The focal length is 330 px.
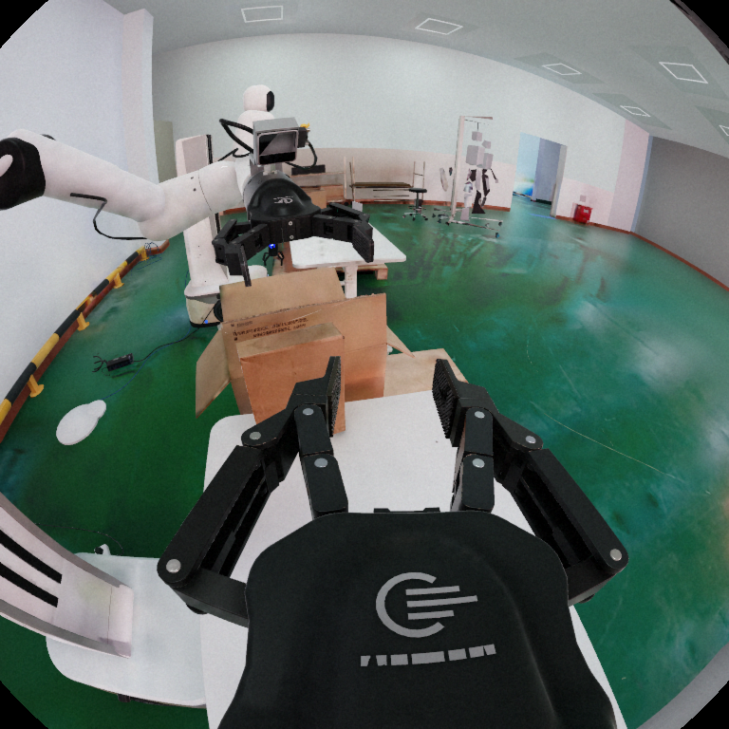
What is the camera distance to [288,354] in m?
0.53

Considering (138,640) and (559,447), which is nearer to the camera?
(138,640)

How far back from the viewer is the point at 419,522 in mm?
75

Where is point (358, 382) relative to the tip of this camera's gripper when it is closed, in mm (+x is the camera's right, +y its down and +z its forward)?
(-28, 44, 724)

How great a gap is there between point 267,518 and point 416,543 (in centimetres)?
55.0

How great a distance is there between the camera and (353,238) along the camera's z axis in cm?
28.7

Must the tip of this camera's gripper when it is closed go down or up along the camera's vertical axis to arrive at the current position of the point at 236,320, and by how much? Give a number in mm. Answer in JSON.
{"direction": "up", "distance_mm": 97}

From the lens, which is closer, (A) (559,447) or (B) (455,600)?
(B) (455,600)

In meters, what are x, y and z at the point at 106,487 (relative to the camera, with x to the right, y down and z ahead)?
(-1.257, 0.600, 1.203)

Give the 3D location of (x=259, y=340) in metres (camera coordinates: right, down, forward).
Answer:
(-0.176, -0.041, 0.537)

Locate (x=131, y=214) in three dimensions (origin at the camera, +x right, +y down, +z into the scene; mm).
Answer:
(-388, -251, 419)

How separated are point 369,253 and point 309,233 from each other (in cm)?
8.6

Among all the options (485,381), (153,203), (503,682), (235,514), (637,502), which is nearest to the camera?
(503,682)

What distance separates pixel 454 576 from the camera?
0.173 feet

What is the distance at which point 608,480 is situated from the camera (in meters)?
1.31

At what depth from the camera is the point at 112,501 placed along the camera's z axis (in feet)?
3.77

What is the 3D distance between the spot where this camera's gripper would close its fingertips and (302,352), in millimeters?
390

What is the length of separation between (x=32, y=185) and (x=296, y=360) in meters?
0.48

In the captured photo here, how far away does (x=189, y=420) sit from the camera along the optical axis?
1.61 meters

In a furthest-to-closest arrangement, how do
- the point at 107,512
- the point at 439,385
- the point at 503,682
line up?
the point at 107,512 > the point at 439,385 > the point at 503,682

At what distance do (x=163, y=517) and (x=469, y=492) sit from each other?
1.52 m

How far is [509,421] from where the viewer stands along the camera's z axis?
0.12 meters

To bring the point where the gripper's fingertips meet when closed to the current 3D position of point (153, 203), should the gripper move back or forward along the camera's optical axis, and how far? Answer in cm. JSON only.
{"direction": "forward", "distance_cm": 26.3}

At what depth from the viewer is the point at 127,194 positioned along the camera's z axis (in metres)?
0.37

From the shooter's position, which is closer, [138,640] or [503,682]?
[503,682]

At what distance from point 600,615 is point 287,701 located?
1.51 metres

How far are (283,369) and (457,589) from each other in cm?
51.7
